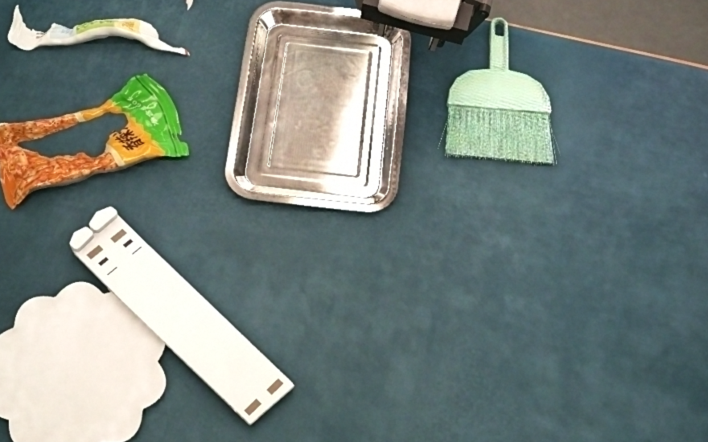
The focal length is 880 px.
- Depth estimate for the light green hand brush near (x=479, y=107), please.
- 974 mm
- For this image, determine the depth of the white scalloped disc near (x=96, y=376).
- 837 mm
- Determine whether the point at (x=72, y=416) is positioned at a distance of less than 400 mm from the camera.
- no
